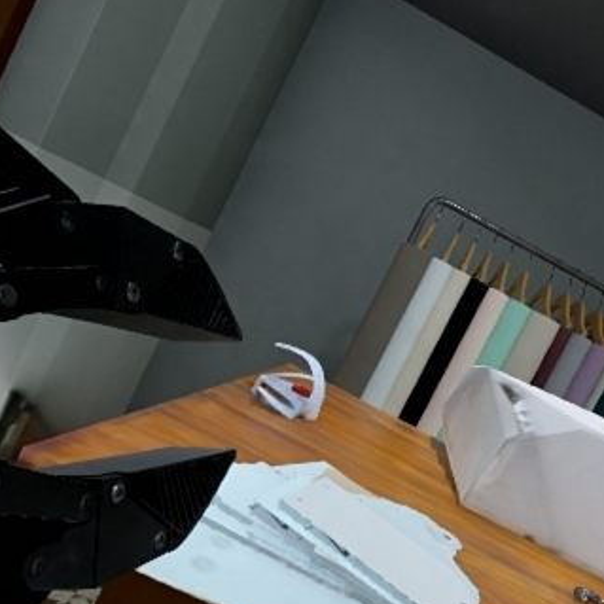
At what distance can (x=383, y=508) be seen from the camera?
1.039 ft

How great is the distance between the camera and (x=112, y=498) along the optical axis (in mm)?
125

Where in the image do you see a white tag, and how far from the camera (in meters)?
(320,510), 0.272 meters

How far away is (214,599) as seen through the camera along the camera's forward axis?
198mm

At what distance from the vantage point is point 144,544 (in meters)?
0.137

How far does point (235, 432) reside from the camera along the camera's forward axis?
1.293ft

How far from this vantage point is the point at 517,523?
16.96 inches

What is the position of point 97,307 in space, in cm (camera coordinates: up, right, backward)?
(-0.4, -4.4, -13.4)

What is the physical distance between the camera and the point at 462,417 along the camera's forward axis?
58.0 centimetres

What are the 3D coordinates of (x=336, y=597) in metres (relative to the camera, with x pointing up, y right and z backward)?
(-0.144, 0.021, -0.227)

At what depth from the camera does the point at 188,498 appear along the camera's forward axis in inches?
6.21
